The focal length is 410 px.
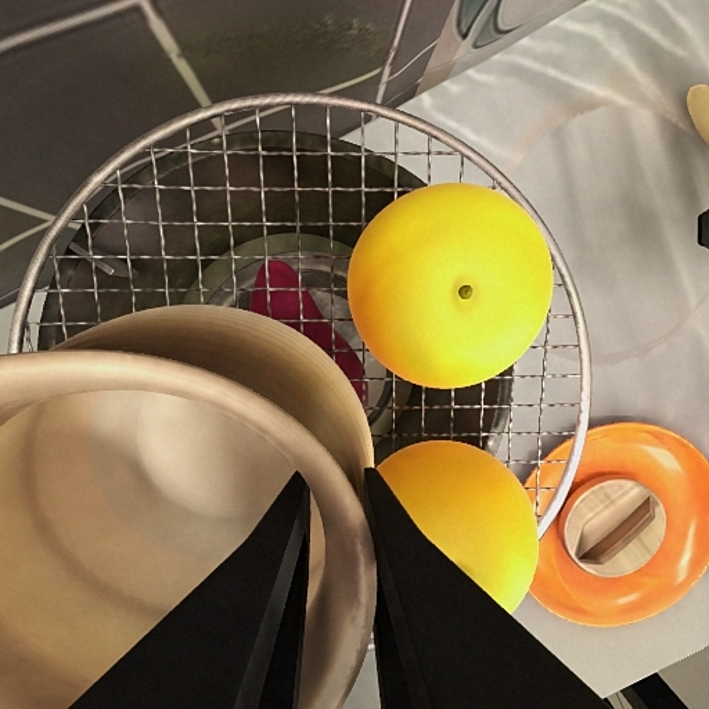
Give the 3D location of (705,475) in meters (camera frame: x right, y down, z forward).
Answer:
(0.321, 0.111, 0.372)

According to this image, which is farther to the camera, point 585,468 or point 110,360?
point 585,468

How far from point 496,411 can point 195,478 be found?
146 mm

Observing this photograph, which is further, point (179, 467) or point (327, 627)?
point (179, 467)

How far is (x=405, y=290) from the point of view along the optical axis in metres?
0.129

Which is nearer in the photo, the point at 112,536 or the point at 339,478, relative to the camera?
the point at 339,478

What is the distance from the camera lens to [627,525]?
0.361 meters

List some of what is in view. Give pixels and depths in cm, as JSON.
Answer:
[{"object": "round silver wire grill mesh", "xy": [582, 424], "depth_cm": 19.1}, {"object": "yellow-orange citrus fruit", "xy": [417, 310], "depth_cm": 13.0}]

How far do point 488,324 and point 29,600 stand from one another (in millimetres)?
157

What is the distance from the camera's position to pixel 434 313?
129 millimetres

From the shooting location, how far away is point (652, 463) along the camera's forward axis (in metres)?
0.379

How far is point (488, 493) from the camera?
0.146 meters

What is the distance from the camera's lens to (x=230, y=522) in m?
0.178

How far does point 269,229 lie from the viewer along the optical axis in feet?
0.843

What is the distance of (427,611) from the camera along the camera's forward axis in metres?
0.052

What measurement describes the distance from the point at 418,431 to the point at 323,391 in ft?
0.547

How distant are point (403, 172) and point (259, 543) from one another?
17.0cm

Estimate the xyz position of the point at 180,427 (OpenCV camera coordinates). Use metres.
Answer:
(-0.074, 0.031, 0.172)
